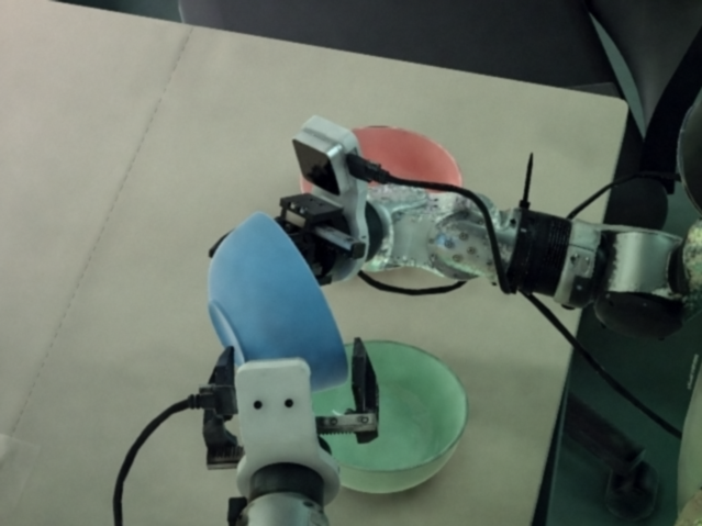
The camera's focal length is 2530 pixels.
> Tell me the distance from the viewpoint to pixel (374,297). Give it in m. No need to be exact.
The depth is 2.0 m.
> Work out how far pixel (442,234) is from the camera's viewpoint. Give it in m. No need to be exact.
It's roughly 1.9 m from the lens.
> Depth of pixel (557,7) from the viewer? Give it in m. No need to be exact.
I'd estimate 2.8 m.
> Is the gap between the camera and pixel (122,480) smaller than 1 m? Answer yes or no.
no
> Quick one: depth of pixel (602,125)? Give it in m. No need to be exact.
2.2 m from the camera.
